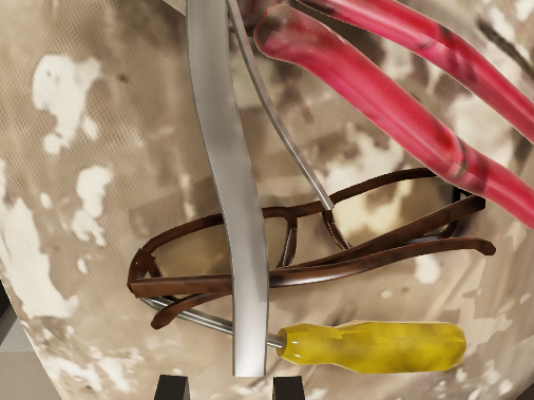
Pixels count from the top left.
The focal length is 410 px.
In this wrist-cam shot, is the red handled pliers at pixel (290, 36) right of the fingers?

Yes.

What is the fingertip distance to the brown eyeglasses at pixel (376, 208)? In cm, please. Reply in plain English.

Around 9.0 centimeters, I'd say.

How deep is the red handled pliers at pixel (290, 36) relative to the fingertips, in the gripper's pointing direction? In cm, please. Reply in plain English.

Around 3.1 centimeters forward.

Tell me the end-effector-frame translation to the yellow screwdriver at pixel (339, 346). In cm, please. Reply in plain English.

Go 4.2 centimeters to the right, 1.7 centimeters down and 4.3 centimeters forward.

